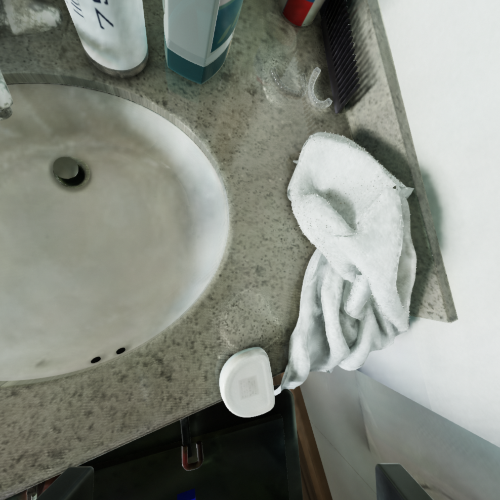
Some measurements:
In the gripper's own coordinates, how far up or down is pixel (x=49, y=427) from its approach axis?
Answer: 0.089 m down
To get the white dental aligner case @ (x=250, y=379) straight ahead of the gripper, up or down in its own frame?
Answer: Down
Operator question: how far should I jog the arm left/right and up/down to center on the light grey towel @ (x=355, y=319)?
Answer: 0.175 m right, 0.018 m up
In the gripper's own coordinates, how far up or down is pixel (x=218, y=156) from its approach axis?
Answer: 0.242 m up
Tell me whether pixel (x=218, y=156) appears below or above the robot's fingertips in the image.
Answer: Above
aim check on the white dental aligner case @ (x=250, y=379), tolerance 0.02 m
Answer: No
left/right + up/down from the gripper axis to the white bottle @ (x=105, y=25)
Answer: 0.130 m left, 0.315 m up
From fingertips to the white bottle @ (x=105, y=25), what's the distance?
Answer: Roughly 0.359 m
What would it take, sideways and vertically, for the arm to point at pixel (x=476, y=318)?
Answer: 0.302 m right, 0.027 m up
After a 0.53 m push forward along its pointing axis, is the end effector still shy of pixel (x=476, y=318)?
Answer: No
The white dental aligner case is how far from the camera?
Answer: Roughly 0.309 m
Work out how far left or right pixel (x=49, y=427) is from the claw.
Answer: 0.212 m left
